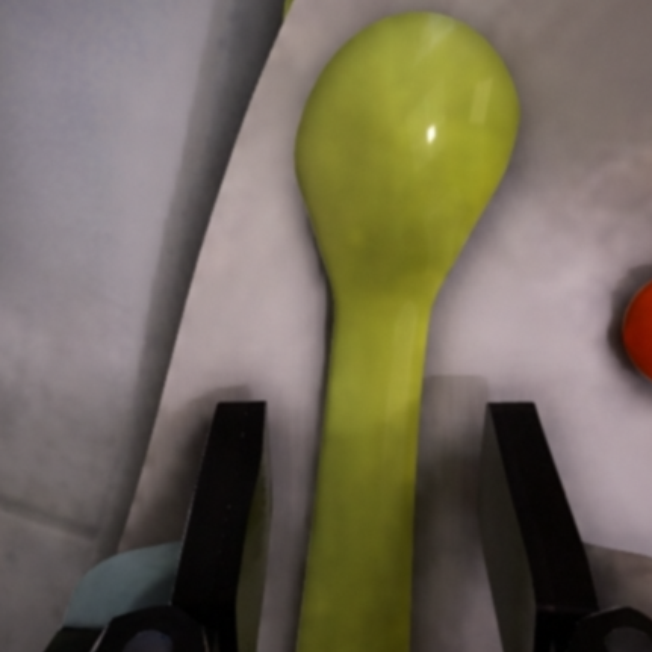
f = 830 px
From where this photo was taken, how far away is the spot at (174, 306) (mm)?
I'd estimate 128 mm.

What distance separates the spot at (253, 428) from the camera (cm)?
The depth is 11.2 cm.

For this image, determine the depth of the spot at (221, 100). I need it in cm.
Around 12.4 cm.

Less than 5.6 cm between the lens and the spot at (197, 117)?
no

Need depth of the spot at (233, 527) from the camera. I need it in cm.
Approximately 9.8 cm.

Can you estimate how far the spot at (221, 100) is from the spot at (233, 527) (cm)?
roughly 6.3 cm

